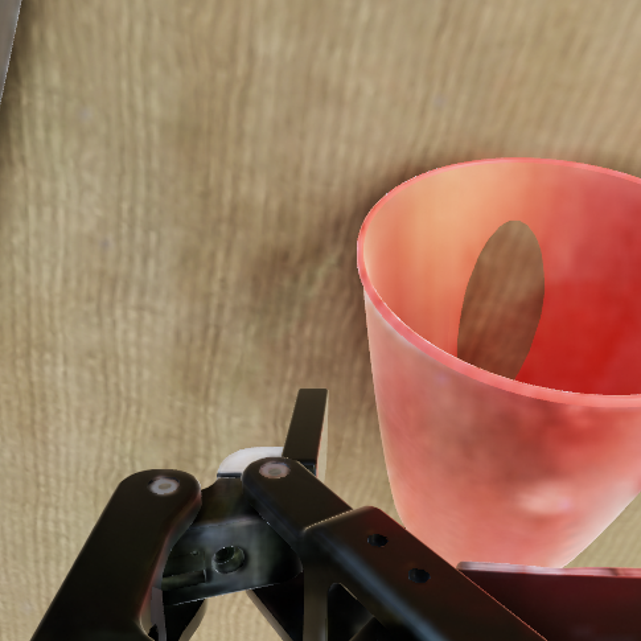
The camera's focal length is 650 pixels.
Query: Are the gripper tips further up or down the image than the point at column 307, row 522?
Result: up
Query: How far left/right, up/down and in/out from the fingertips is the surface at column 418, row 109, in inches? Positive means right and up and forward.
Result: (-0.7, 2.9, 0.2)
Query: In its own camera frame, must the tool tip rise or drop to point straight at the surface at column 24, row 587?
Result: down
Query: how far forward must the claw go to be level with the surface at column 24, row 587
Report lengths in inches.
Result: 1.6
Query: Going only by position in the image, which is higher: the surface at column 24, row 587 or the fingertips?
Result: the fingertips
